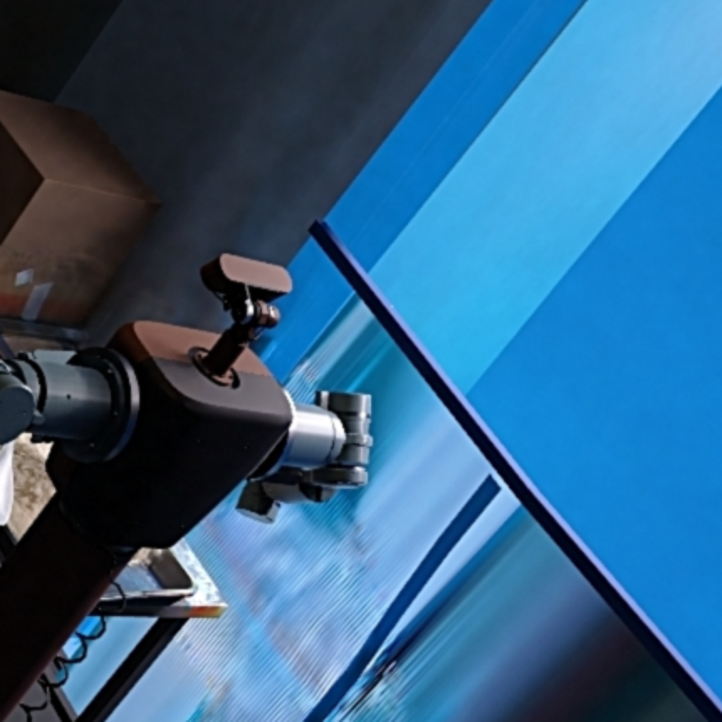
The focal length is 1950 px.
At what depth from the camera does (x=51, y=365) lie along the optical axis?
8.776 ft

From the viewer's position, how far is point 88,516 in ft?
9.34

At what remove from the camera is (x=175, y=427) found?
9.028 ft

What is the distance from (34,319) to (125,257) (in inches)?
8.91

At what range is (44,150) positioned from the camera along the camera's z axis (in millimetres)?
3782

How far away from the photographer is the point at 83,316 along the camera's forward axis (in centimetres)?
405.1

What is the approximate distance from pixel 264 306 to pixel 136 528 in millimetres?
384

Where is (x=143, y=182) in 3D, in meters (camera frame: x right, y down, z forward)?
(-0.444, -0.365, 3.979)

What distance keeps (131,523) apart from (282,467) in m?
0.34

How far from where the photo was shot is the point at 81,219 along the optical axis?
3.83m

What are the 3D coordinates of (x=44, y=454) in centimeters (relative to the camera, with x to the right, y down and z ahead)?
(-58.0, 17.0, 354.6)

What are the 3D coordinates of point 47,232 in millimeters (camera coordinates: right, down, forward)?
(-611, -251, 3793)

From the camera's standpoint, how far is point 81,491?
284.8cm

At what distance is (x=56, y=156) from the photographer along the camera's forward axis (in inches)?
149.34

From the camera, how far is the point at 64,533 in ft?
9.57

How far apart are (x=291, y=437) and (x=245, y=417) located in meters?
0.17

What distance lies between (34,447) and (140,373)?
0.83 metres
